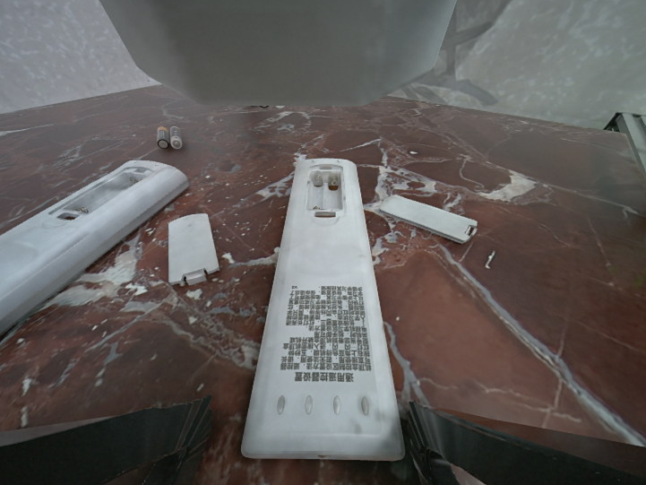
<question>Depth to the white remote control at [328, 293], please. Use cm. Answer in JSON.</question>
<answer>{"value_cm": 10.6}</answer>
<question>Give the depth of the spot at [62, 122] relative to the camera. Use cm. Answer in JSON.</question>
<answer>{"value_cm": 33.6}</answer>
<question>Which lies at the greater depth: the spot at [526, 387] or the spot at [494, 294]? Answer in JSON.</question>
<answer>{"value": "spot at [494, 294]"}</answer>
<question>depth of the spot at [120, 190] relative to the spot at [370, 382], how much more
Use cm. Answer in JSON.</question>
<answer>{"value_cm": 10.3}</answer>
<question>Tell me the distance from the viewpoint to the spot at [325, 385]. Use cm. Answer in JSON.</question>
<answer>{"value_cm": 8.1}</answer>
